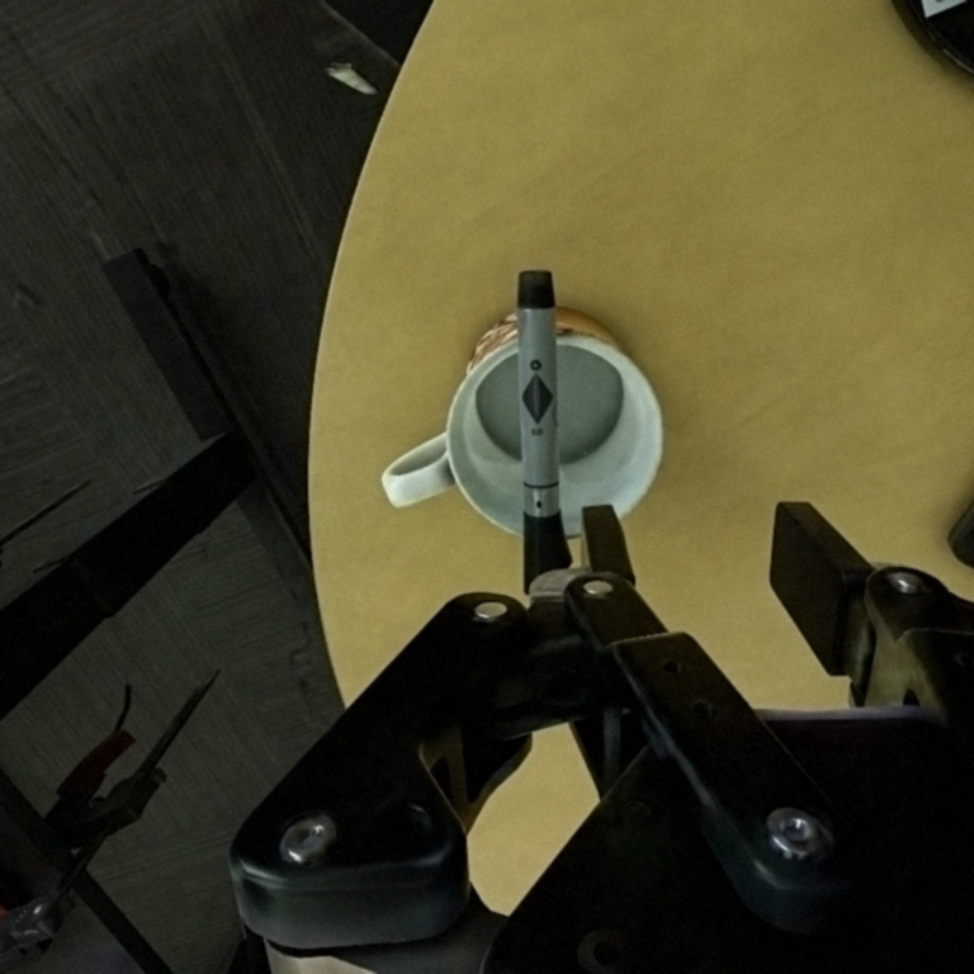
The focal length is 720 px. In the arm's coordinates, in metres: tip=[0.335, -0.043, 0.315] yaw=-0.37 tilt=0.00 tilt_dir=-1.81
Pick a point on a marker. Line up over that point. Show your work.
Marker: pixel (539, 477)
Spot straight below the gripper: (598, 358)
Error right in the picture ≈ -0.034 m
Error up in the picture ≈ -0.029 m
Picture right, in the arm's axes = (cos(yaw), sin(yaw)) = (cos(-0.37), sin(-0.37)) = (0.932, -0.362)
Picture up, in the arm's axes = (-sin(yaw), cos(yaw)) = (0.362, 0.932)
Move = error right × picture right + error up × picture up = -0.034 × (0.932, -0.362) + (-0.029) × (0.362, 0.932) = (-0.042, -0.015) m
Target = tip + move = (0.335, -0.043) + (-0.042, -0.015) = (0.293, -0.058) m
Distance to move = √((-0.042)² + (-0.015)²) = 0.045 m
Lined up to begin with (within 0.02 m)? 0.045 ≥ 0.02, so no
